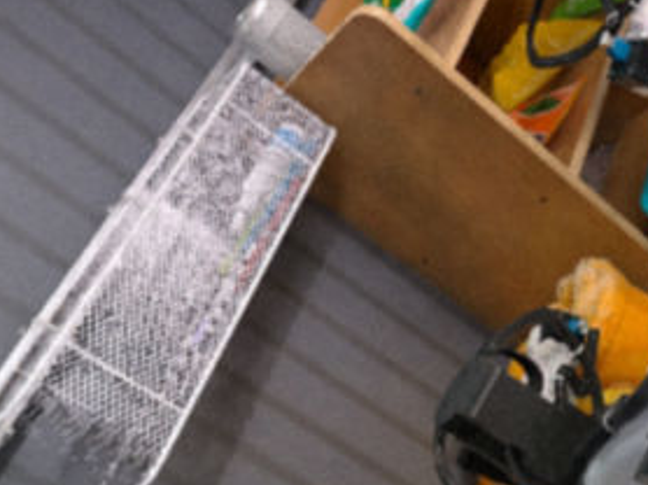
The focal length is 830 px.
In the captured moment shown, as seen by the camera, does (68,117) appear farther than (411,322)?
No

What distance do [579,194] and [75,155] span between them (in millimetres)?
450

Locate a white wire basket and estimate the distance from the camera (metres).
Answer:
(175,427), 0.561 metres

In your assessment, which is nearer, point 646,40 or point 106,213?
point 646,40

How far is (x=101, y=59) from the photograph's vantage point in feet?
2.711

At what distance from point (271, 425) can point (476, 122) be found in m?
0.328

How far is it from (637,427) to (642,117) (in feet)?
2.443

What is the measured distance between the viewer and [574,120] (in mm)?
780

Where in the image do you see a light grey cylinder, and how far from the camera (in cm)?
(271, 33), 76.9 cm

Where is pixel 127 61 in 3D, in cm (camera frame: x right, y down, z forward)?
(-19.0, -17.4, 84.2)

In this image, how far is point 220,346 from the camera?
60.6 cm

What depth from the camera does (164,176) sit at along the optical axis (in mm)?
773

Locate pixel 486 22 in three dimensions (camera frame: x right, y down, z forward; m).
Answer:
(0.198, -0.265, 1.020)

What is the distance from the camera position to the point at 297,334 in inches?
32.13

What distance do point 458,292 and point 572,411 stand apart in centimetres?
41.9

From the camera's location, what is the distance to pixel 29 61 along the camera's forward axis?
780 millimetres

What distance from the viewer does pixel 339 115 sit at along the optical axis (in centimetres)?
77.9

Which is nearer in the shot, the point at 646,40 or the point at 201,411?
the point at 646,40

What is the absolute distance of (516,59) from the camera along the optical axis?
2.893 ft
